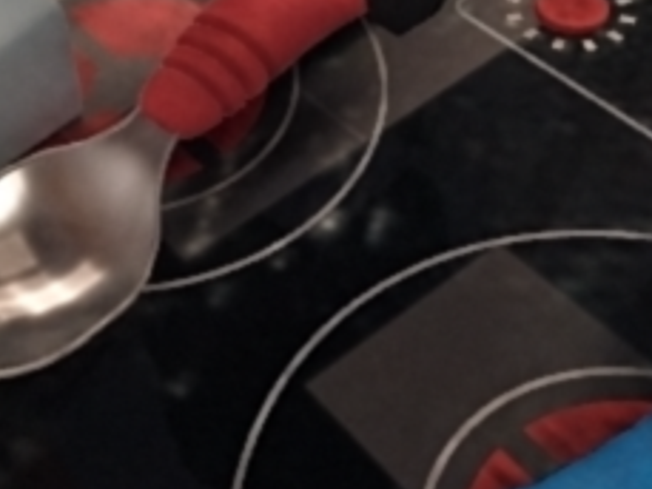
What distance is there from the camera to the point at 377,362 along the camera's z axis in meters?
0.126

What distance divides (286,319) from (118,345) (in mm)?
25

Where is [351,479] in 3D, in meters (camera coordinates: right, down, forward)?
(0.003, 0.031, 0.115)

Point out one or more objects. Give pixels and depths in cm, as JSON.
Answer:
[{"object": "cube", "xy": [1, 100], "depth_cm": 13.0}]

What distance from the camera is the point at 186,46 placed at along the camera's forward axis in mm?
139

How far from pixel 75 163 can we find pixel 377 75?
0.187 feet

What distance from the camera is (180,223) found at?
0.137 metres

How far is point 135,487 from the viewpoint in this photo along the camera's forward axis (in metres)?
0.111

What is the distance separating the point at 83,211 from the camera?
0.133 metres

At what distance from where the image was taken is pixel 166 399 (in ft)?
0.390

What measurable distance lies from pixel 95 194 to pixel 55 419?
0.124ft

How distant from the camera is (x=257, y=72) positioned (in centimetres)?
13.8

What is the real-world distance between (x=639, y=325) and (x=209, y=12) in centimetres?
8.0

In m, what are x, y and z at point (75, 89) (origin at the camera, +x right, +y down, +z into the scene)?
(-0.043, -0.027, 0.142)

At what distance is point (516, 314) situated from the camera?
0.434 ft
